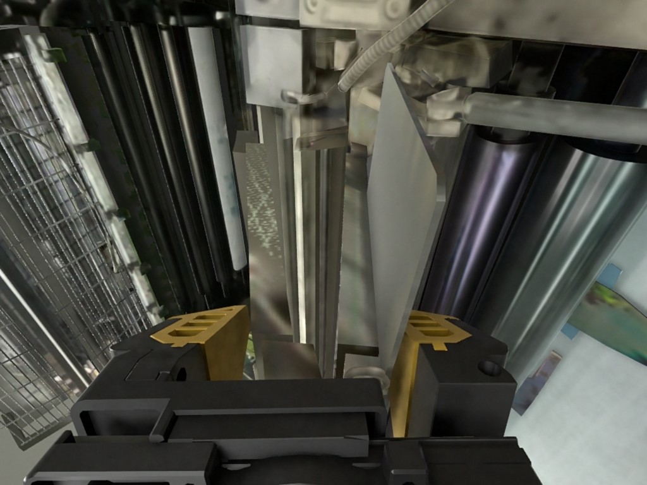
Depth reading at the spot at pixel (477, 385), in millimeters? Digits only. 85
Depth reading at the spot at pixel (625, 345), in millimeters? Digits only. 333
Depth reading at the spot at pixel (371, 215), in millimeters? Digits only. 188
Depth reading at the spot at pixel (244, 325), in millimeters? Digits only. 155
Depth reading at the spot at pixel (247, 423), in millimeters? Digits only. 70
